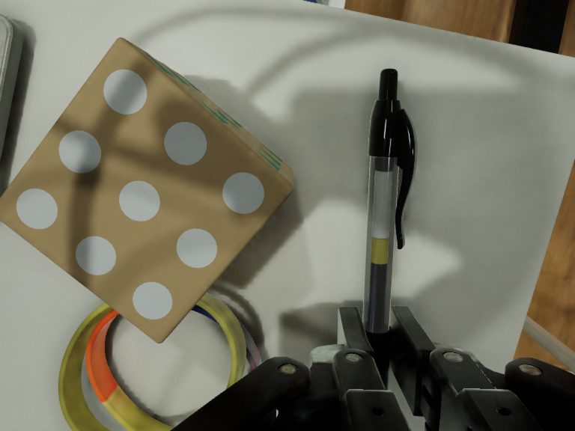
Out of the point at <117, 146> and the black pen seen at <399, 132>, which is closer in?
point at <117, 146>
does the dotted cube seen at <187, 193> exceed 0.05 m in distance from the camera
Yes
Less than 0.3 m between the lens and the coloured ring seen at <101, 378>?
Yes
